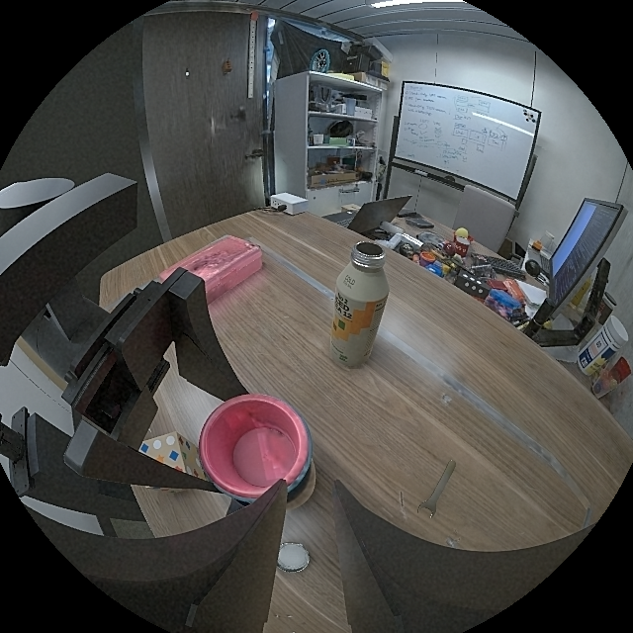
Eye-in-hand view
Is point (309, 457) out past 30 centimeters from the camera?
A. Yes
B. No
B
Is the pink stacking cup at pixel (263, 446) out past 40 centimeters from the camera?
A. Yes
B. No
B
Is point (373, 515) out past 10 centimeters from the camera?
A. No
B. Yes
A
